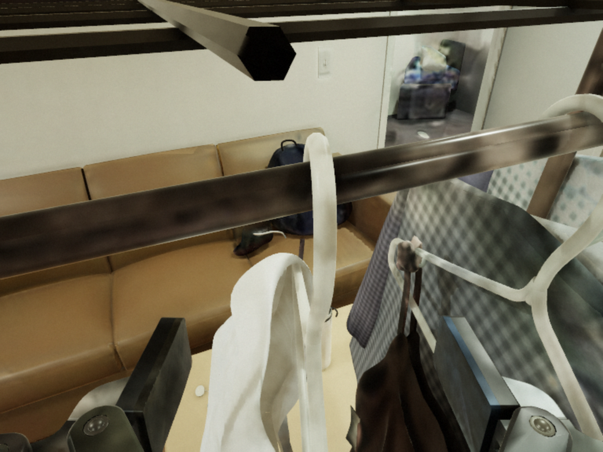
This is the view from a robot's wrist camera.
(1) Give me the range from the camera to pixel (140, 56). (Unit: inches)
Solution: About 63.8 inches
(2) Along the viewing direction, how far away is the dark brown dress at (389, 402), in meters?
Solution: About 0.425 meters
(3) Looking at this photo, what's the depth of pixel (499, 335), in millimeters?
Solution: About 320 millimeters
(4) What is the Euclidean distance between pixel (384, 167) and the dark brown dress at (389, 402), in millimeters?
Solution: About 375 millimeters
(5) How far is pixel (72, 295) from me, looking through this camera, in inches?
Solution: About 61.1 inches
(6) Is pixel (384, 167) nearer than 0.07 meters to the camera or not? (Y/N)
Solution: N
